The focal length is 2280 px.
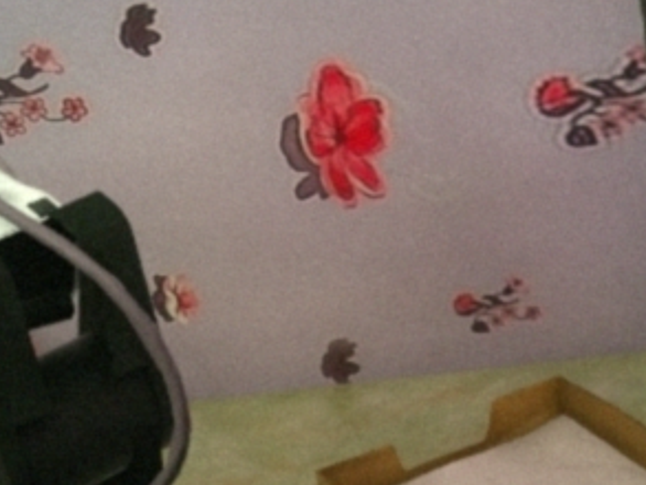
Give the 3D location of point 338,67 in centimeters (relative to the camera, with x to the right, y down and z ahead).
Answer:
(1.2, -13.7, 178.1)

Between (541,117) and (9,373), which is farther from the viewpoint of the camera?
(541,117)

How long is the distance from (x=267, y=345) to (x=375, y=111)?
8.90 inches

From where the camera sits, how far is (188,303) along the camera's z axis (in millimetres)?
1877

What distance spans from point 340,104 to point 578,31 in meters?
0.196

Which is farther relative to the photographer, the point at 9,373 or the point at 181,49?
the point at 181,49

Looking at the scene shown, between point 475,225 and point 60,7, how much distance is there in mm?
370

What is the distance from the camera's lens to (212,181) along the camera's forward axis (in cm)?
183.3

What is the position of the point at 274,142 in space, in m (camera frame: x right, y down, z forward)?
(-0.039, -0.080, 1.812)

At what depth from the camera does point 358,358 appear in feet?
6.149

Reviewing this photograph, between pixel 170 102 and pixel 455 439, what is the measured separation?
35.0 centimetres

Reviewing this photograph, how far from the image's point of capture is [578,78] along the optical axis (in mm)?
1757

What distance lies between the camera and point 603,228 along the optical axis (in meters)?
1.801

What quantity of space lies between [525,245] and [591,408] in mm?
198

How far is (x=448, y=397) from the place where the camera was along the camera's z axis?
5.987ft

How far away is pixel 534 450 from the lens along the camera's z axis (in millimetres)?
1662

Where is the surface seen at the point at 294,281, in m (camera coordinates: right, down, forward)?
(-0.023, 0.031, 1.856)

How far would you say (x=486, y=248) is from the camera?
1821 mm

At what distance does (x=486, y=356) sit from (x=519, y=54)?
0.851 feet

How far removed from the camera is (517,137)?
5.848 feet

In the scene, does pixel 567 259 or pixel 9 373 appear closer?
pixel 9 373
